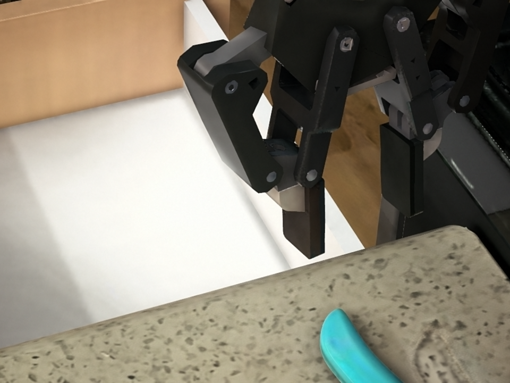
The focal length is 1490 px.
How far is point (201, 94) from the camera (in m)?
0.55
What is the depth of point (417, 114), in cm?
59.6
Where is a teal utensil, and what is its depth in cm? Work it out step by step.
Pixel: (340, 354)
Opposite edges: (335, 374), (368, 346)
Apparent span = sqrt((368 - 335)**2 + (374 - 346)**2) = 43 px
Actual span ~ 2.1 cm
Depth = focal length * actual span / apparent span = 1490 * 2.1 / 43 = 72.8 cm
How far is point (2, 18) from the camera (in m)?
0.95
